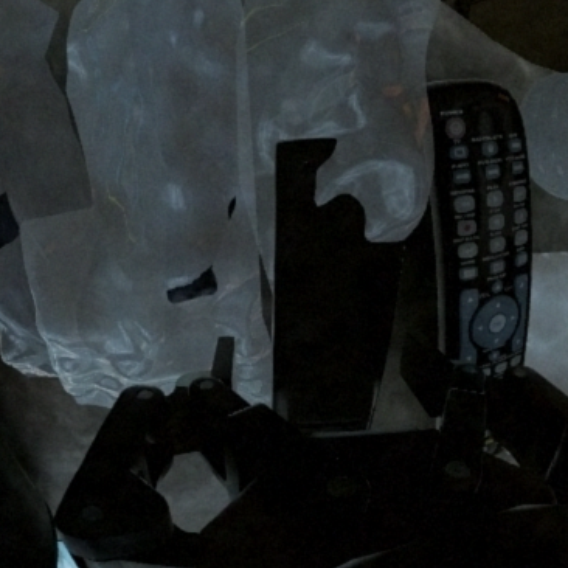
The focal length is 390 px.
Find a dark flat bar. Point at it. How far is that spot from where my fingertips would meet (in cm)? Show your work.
Where the fingertips would meet: pixel (318, 345), depth ≈ 17.0 cm
Dark flat bar: pixel (357, 306), depth ≈ 14.6 cm
Ahead = object depth - fingertip depth = 14.6 - 17.0 = -2.4 cm
Right of the fingertips ≈ 1.2 cm
Down from the fingertips ≈ -1.9 cm
Total distance = √(ahead² + right² + down²) = √((-2.4)² + 1.2² + (-1.9)²) = 3.3 cm
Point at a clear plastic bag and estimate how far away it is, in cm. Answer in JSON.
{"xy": [162, 297], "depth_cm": 11.7}
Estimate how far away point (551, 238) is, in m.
0.17
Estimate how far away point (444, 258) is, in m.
0.14
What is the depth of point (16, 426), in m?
0.19
